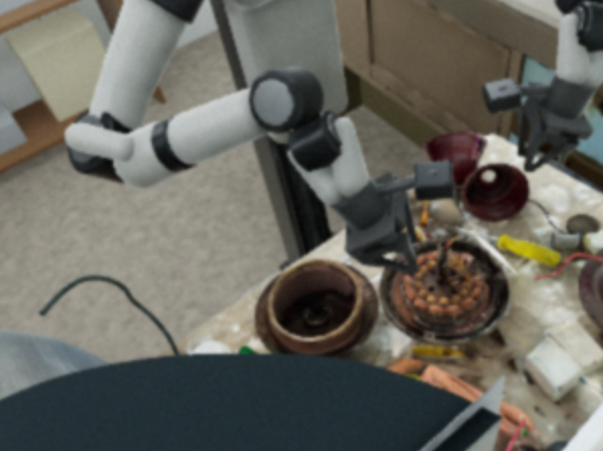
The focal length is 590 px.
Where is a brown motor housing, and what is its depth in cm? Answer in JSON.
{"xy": [298, 298], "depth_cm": 98.0}
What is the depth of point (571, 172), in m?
1.257
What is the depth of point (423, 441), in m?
0.302
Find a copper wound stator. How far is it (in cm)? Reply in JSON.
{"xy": [438, 282], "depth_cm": 88.8}
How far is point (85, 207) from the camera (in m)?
2.410
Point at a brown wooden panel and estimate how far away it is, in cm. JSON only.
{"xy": [429, 69], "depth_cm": 149.9}
